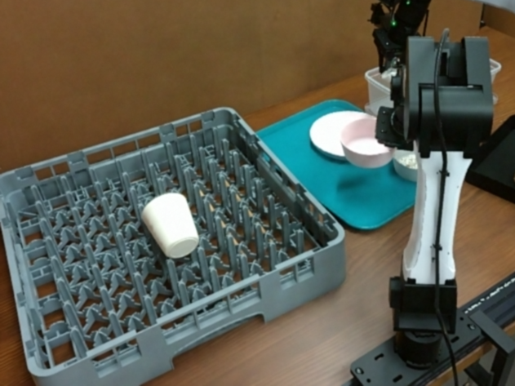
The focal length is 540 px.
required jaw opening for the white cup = 2.7 in.
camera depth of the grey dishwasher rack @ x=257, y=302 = 33.4 in.
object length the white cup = 4.1 in.
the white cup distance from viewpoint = 33.3 in.
